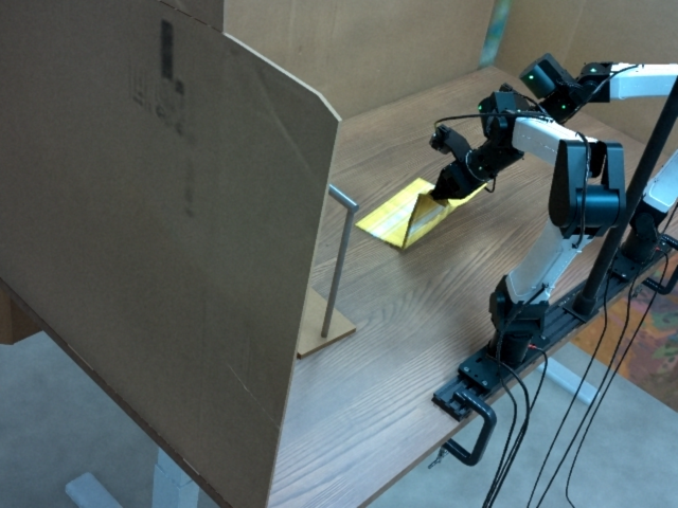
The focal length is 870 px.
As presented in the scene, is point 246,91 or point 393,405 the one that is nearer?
point 246,91

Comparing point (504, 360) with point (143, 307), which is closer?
point (143, 307)

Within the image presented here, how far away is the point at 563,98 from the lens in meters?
1.693

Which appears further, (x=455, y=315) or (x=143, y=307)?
(x=455, y=315)

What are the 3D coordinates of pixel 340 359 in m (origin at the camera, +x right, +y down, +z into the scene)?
(0.003, 0.181, 1.501)

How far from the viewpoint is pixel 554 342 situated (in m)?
1.623

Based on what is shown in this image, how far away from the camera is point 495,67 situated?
2578 millimetres

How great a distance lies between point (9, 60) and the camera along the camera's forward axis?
1189 millimetres

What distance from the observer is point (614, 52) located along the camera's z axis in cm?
231.2

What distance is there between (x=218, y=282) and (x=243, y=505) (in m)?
0.355

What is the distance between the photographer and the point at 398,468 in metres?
1.336

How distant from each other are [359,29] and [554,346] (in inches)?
34.86

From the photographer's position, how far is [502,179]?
6.796 feet

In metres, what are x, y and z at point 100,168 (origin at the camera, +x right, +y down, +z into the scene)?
(-0.310, -0.111, 1.133)

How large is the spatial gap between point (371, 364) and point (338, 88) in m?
0.832

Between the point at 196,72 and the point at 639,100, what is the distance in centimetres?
169.8

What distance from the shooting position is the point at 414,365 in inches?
59.84

